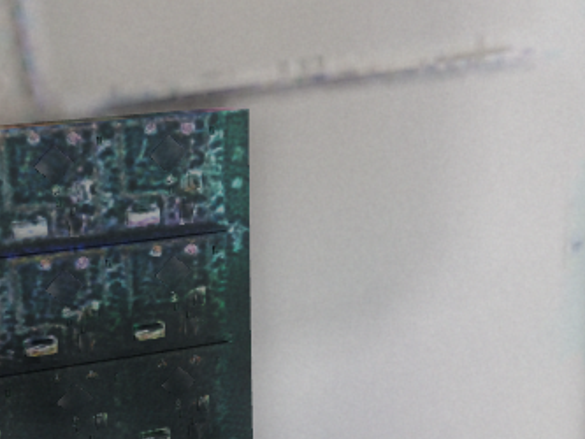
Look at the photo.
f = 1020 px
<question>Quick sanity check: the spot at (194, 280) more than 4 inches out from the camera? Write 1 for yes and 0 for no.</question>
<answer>1</answer>
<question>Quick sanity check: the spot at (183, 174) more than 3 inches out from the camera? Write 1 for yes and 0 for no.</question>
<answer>1</answer>
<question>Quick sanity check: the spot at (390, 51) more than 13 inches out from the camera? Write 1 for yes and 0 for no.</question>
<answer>0</answer>
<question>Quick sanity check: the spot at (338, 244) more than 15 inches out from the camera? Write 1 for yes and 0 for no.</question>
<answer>0</answer>
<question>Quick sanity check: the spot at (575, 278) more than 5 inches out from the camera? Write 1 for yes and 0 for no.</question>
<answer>1</answer>
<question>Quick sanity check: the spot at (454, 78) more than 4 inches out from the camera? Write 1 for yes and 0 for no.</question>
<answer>1</answer>
